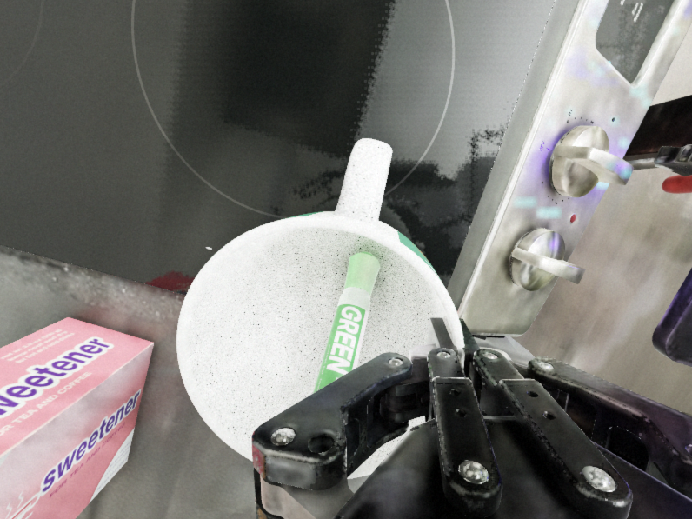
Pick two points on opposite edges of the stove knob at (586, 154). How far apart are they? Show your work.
Actual size ~ 4.7 cm
Edge pixels: (579, 126), (595, 185)
Size in pixels = sqrt((595 - 579)**2 + (185 - 126)**2) = 61 px
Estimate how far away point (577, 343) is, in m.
1.319
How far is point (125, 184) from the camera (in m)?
0.234
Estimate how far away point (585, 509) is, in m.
0.066
